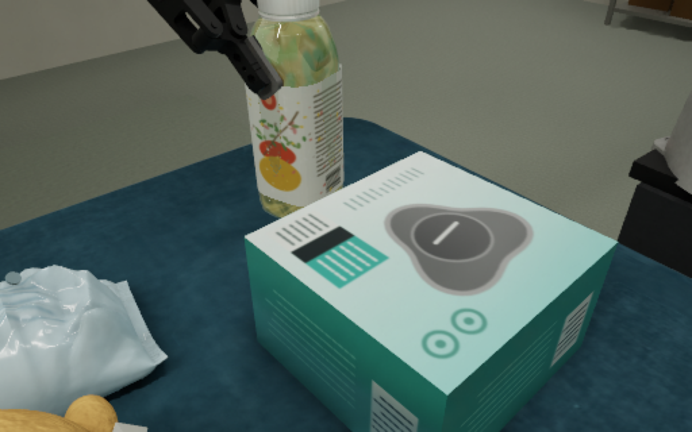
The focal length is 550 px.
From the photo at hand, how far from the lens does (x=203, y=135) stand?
2260 mm

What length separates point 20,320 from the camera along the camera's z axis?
32.4 cm

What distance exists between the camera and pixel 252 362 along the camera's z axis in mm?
382

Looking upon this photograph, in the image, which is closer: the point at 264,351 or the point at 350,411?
the point at 350,411

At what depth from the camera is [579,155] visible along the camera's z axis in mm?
2124

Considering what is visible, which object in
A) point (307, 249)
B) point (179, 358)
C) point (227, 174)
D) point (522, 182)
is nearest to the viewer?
point (307, 249)

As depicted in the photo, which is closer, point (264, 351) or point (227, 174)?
point (264, 351)

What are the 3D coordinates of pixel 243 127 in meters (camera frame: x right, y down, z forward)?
(-0.429, -0.372, 2.323)

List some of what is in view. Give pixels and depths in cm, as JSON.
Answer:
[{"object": "teal box", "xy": [398, 254], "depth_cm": 32.9}, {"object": "drink bottle", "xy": [310, 124], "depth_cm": 38.0}]

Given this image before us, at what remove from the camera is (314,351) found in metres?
0.33

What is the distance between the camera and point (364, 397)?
308 mm

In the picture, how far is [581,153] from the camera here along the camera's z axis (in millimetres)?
2142

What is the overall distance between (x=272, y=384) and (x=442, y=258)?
0.470 ft

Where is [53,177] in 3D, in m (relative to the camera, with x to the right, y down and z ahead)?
(-1.052, -0.138, 1.985)

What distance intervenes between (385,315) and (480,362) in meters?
0.05

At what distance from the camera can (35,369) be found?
1.038ft

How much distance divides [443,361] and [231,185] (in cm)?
36.6

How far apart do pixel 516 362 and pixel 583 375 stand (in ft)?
0.34
